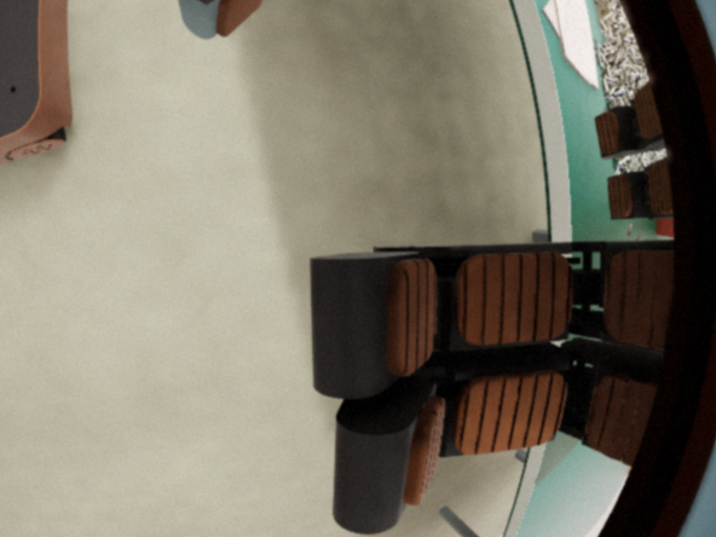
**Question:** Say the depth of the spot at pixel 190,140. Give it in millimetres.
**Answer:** 765 millimetres.

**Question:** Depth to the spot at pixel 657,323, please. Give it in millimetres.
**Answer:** 49 millimetres.

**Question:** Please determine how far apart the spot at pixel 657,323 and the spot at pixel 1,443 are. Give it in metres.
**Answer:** 1.396 metres.

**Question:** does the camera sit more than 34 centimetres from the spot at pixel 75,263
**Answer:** Yes.

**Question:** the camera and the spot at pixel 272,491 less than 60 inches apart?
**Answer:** Yes.

